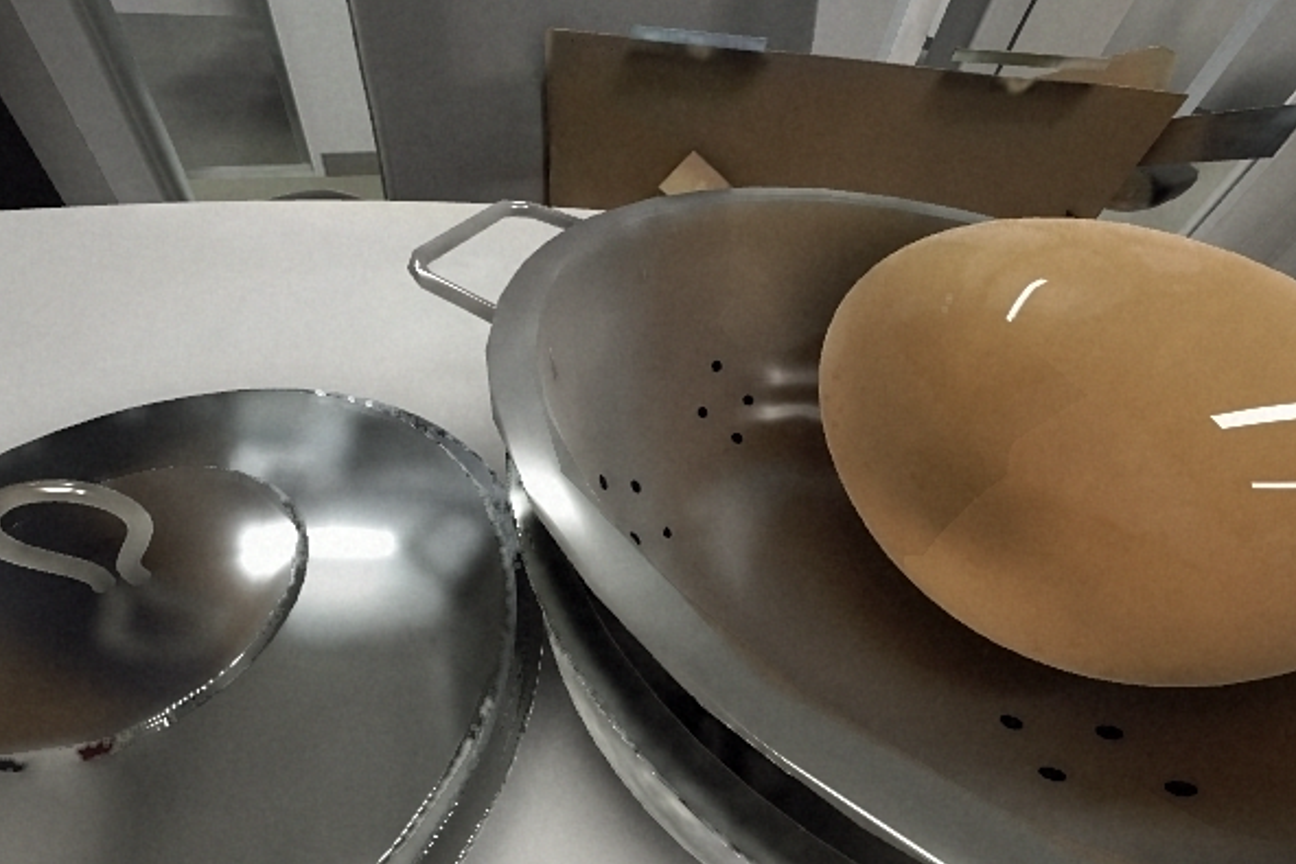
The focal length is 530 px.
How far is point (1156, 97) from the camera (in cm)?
36.4
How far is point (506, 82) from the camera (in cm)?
40.4
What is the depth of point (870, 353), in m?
0.06
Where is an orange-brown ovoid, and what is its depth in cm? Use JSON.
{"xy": [1082, 534], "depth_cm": 4.6}
